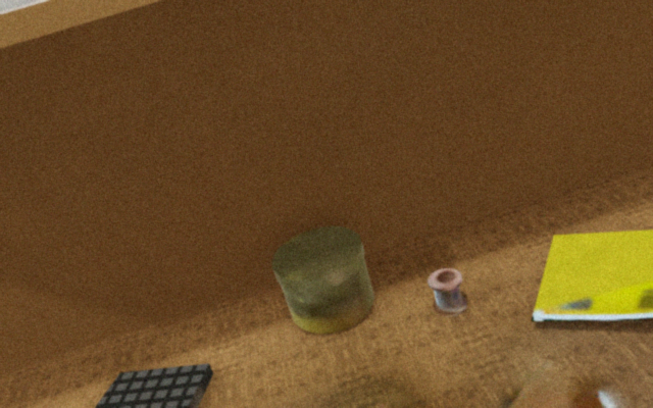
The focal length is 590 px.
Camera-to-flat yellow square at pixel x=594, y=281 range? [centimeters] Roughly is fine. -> approx. 47 cm
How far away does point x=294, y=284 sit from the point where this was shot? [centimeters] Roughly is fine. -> approx. 49 cm
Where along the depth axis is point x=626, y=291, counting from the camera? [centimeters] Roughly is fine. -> approx. 44 cm
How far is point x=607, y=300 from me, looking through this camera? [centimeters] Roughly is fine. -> approx. 44 cm
